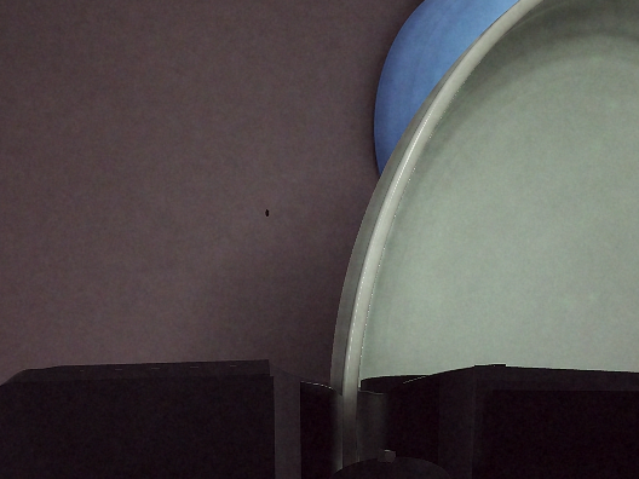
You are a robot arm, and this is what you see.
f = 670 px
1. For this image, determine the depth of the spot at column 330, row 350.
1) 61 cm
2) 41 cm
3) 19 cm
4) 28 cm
4
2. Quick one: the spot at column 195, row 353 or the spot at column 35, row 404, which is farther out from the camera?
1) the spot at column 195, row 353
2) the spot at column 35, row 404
1
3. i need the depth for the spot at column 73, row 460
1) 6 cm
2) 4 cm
1
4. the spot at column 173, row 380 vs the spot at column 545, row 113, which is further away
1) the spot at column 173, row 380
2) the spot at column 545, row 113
2
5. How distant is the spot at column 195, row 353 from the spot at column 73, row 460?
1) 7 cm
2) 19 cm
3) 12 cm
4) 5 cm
2
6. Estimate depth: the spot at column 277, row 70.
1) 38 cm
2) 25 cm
2
